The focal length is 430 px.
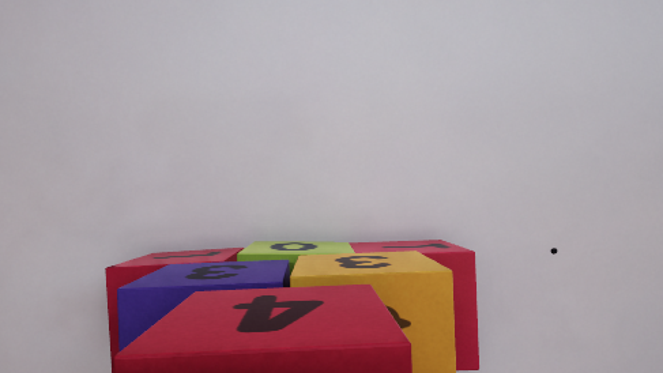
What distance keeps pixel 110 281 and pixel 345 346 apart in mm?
141

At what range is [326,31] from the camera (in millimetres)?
233

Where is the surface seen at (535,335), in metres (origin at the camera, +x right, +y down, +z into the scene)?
(0.111, 0.081, 0.231)

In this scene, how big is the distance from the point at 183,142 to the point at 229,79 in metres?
0.042

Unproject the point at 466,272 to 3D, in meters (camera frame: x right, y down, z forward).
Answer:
(0.057, 0.037, 0.181)

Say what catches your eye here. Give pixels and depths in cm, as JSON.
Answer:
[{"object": "green letter block", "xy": [289, 252], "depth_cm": 18.2}]

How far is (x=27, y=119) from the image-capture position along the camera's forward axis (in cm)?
22.6

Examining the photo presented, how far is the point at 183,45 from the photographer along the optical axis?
0.230 m

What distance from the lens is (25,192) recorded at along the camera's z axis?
0.737ft

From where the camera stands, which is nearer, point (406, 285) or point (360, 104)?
point (406, 285)

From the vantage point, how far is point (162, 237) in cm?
22.6

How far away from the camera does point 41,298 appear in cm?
22.3

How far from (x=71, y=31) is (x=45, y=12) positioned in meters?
0.017

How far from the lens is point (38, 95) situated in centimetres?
22.6

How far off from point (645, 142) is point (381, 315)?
0.734ft

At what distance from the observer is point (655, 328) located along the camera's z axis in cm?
23.3

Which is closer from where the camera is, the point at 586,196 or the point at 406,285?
the point at 406,285

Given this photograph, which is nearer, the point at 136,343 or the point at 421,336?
the point at 136,343
